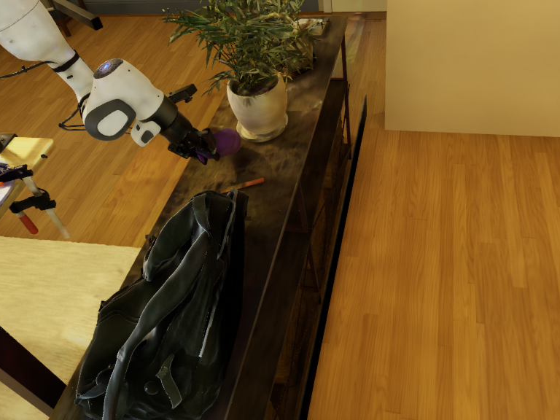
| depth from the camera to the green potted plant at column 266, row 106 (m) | 1.34 |
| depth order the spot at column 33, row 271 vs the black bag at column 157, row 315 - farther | spot at column 33, row 271 |
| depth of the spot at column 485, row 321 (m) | 1.74 |
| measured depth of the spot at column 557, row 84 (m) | 2.14 |
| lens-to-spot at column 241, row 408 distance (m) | 1.21 |
